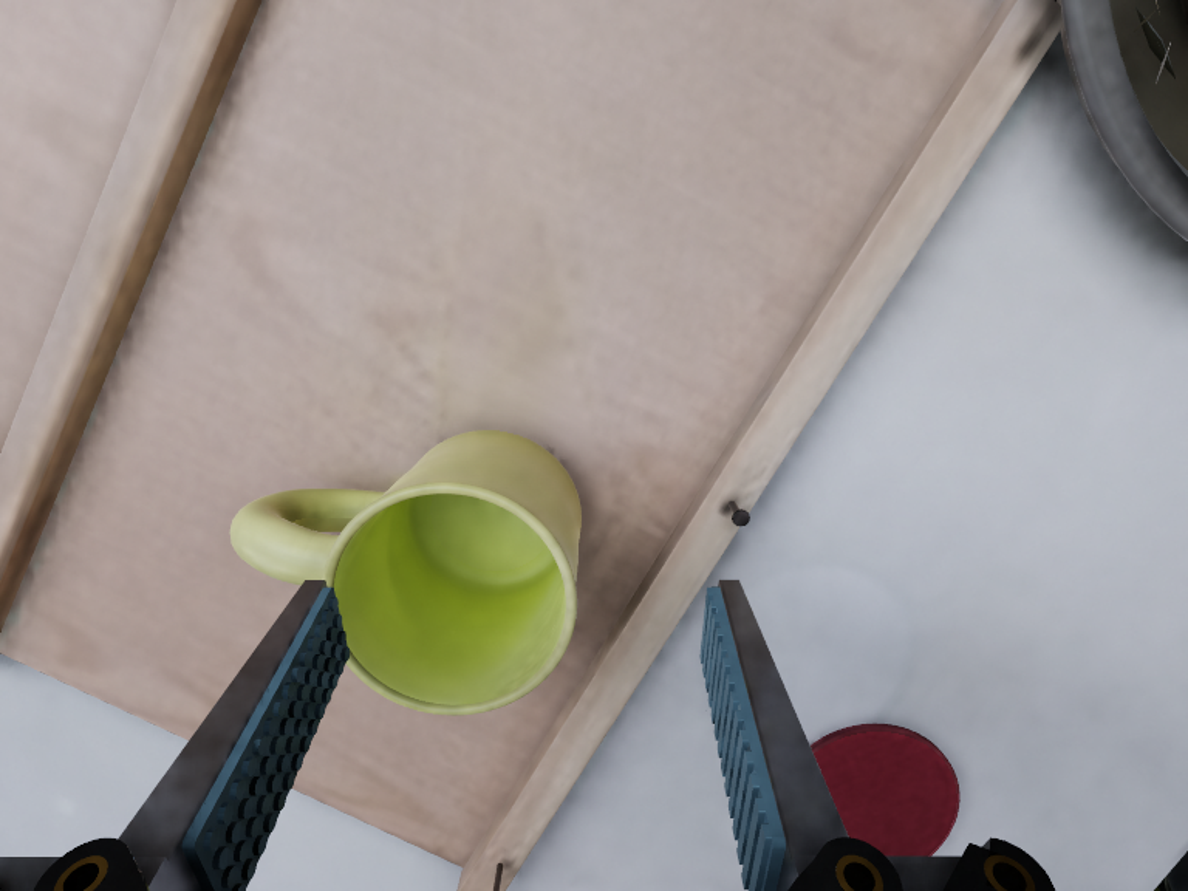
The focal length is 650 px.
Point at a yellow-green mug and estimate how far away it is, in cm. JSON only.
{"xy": [501, 563], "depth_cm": 29.6}
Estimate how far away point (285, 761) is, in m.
0.12
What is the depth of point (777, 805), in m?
0.10
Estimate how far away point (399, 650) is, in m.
0.23
